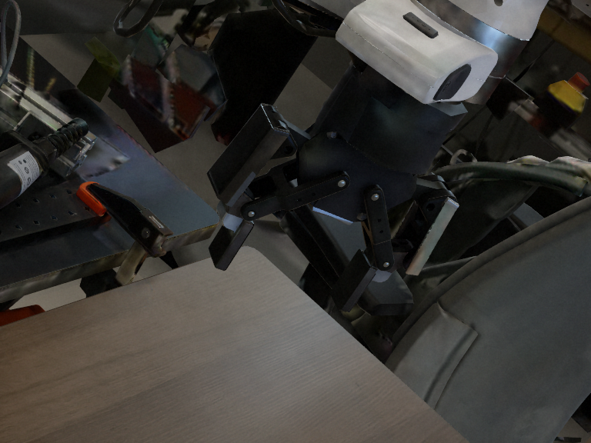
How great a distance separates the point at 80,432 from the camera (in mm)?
1059

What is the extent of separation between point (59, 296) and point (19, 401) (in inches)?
57.38

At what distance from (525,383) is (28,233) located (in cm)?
78.3

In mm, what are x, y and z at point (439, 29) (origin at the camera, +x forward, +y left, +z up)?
(748, -79, 105)

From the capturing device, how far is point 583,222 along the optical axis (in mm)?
1571

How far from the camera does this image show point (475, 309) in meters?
1.670

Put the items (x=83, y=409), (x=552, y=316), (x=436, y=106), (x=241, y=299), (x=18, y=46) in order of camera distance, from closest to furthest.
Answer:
(x=436, y=106) → (x=83, y=409) → (x=241, y=299) → (x=18, y=46) → (x=552, y=316)

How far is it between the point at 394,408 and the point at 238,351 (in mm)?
177

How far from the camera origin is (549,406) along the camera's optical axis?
181.9 cm

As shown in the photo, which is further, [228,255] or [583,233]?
[583,233]

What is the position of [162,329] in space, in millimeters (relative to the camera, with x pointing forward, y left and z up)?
(1235, 120, -98)

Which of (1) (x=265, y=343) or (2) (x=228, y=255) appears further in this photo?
(1) (x=265, y=343)

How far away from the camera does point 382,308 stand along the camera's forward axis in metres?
1.669

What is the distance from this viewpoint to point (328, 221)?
1.747 meters

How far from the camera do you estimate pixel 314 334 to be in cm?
137.4

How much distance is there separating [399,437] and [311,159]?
1.832 ft

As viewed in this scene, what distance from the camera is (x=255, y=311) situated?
1.349 meters

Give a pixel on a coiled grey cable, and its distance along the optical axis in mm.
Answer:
(4, 75), 1253 mm
